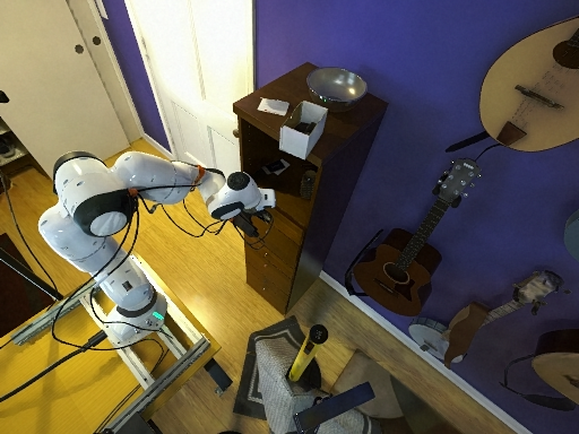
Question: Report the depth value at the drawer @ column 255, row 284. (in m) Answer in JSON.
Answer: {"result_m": 2.0}

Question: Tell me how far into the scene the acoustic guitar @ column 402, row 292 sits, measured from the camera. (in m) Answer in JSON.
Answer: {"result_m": 1.4}

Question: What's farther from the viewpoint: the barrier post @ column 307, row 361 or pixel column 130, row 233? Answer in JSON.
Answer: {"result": "pixel column 130, row 233"}

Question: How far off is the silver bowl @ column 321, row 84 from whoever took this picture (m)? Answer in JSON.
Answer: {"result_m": 1.0}

